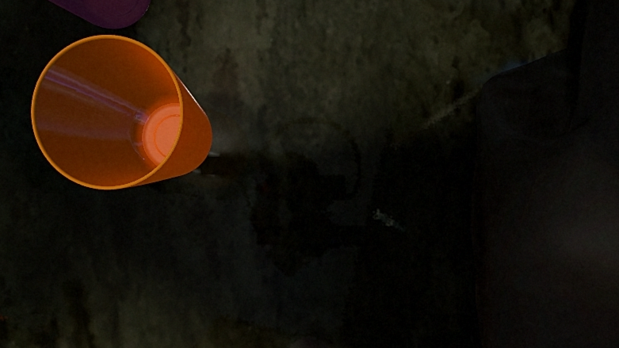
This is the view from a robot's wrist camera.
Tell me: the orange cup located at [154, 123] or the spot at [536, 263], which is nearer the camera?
spot at [536, 263]
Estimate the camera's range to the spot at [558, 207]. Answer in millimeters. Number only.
191
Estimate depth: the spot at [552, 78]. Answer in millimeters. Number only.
230
